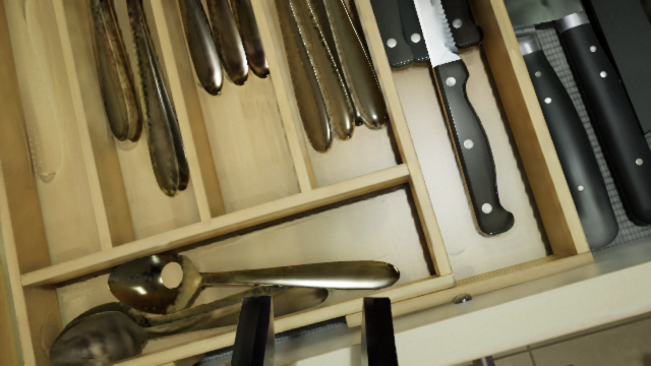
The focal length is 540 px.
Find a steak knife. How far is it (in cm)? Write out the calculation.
Position in the image: (495, 223)
Edge pixels: (446, 120), (476, 111)
Size in the image = √((476 − 446)² + (120 − 111)²) = 31 px
Physical size ≈ 1.8 cm
Depth = focal length × physical size ÷ size in the image = 540 × 1.8 ÷ 31 = 31.4 cm
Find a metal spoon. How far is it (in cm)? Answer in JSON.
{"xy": [95, 332], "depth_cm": 32.8}
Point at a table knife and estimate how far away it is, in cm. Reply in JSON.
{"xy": [339, 102], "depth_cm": 32.8}
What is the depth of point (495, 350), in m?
0.223
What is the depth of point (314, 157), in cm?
33.0
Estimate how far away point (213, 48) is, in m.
0.341
